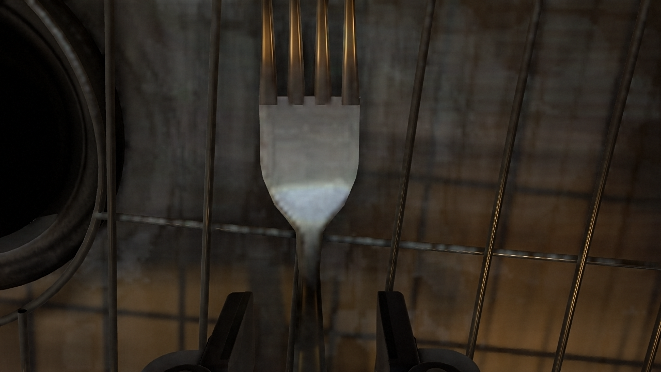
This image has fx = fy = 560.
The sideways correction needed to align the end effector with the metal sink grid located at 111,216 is 57 mm to the left.
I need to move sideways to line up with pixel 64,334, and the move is 93 mm to the left.
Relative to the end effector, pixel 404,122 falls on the right.
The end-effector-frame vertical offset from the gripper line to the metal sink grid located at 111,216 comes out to 28 mm up.
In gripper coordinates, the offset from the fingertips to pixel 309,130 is 1 mm to the left, 52 mm up and 5 mm forward.
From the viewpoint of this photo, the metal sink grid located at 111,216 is 154 mm away.
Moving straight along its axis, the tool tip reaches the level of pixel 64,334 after 45 mm.
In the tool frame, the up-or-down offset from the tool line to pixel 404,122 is 49 mm up.
